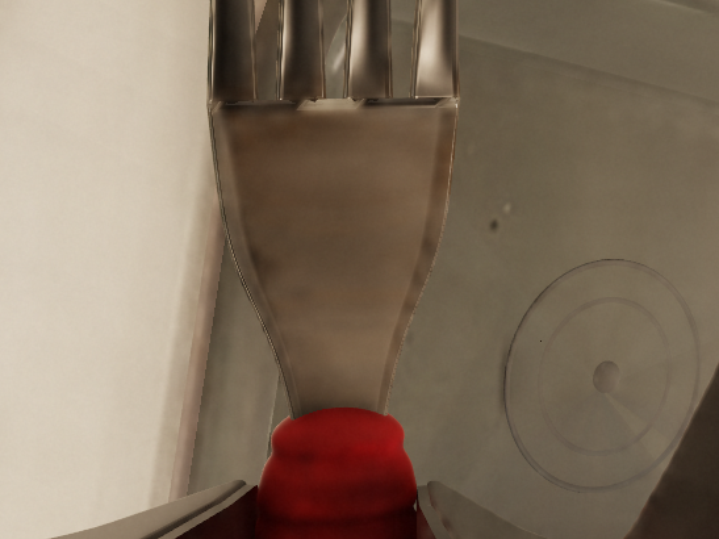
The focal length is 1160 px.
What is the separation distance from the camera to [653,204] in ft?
0.94

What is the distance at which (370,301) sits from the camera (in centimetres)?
11.6

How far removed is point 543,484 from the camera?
281 mm

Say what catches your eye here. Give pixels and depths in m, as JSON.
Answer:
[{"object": "fork", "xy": [366, 170], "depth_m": 0.116}]

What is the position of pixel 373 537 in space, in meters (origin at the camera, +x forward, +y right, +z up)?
(0.112, 0.001, -0.026)

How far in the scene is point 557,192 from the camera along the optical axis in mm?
275

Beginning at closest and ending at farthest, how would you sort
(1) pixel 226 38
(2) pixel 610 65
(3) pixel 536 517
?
(1) pixel 226 38, (2) pixel 610 65, (3) pixel 536 517

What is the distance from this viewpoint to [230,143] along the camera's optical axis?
114 mm

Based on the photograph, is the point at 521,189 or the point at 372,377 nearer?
the point at 372,377

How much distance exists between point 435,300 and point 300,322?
15.1 centimetres

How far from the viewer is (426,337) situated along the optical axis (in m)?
0.27

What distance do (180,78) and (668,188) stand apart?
15.5cm

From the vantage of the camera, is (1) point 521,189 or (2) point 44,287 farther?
(1) point 521,189

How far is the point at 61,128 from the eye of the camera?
16.7 centimetres

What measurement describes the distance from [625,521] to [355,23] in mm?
210

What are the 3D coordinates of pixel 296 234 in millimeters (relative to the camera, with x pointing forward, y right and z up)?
(116, -6, 3)

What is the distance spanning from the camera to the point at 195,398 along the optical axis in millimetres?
175

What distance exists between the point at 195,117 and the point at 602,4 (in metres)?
0.08
